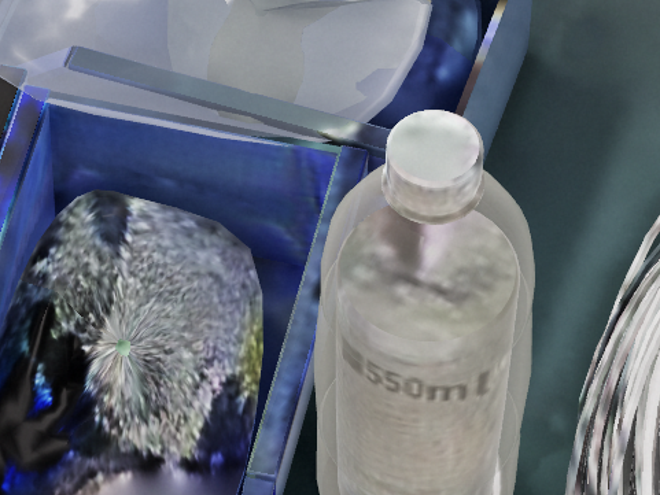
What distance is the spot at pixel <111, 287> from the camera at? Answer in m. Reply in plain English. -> The spot at pixel <111, 287> appears at a camera distance of 1.55 m.
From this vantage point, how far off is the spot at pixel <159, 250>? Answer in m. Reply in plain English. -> From where the picture was taken, the spot at pixel <159, 250> is about 1.56 m away.
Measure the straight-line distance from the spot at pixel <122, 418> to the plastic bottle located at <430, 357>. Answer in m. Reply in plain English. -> Straight-line distance, the spot at pixel <122, 418> to the plastic bottle located at <430, 357>: 0.14 m.
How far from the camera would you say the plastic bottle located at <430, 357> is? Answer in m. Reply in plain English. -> The plastic bottle located at <430, 357> appears at a camera distance of 1.43 m.
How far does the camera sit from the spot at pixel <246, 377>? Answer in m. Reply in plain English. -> The spot at pixel <246, 377> appears at a camera distance of 1.55 m.
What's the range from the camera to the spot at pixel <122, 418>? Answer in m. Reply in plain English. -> The distance between the lens and the spot at pixel <122, 418> is 1.52 m.
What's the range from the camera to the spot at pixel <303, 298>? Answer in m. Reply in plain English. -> From the look of it, the spot at pixel <303, 298> is 1.52 m from the camera.
